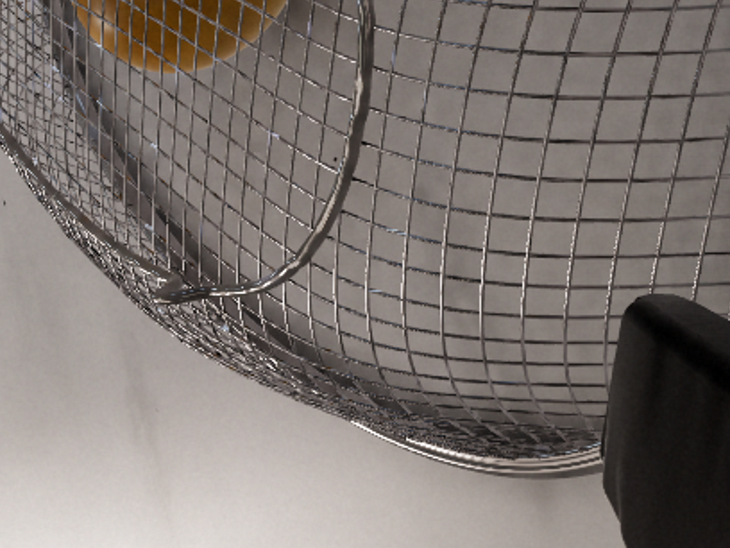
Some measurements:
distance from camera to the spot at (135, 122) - 383 mm
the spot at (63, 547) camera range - 490 mm
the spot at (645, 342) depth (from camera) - 128 mm
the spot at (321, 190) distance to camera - 308 mm
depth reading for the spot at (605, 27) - 230 mm
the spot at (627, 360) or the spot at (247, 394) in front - The spot at (627, 360)
